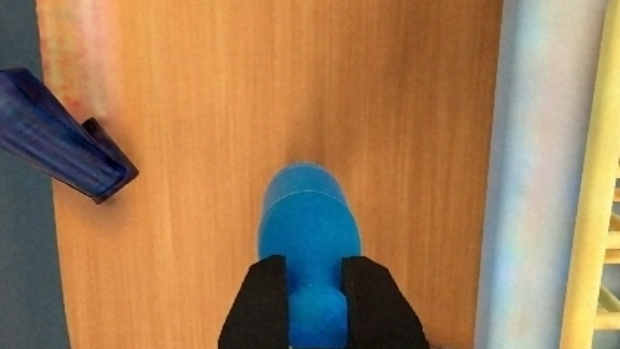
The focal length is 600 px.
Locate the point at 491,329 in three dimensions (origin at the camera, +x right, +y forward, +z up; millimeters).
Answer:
(57, 192, -49)

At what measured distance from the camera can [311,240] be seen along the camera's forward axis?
0.168 meters

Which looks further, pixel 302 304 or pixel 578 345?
pixel 578 345

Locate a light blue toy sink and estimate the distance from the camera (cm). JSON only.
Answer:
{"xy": [530, 97], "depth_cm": 17.2}

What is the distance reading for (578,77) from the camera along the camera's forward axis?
0.171 meters

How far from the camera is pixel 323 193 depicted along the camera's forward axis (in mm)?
192

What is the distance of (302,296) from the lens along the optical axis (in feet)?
0.462

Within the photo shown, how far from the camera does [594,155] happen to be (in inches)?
6.77

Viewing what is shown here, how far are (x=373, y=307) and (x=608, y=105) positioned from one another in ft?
0.288

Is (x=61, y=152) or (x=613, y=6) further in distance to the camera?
(x=61, y=152)

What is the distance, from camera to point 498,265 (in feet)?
0.610

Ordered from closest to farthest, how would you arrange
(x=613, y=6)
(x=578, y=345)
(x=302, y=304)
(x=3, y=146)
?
1. (x=302, y=304)
2. (x=613, y=6)
3. (x=578, y=345)
4. (x=3, y=146)

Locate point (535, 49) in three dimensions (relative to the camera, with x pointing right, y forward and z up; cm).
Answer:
(6.3, 16.9, 3.5)

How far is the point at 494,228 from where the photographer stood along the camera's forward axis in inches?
7.33

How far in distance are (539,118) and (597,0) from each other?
3.5cm

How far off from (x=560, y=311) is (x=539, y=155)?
0.170 feet

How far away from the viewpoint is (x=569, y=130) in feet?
0.575

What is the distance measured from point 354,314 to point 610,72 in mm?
97
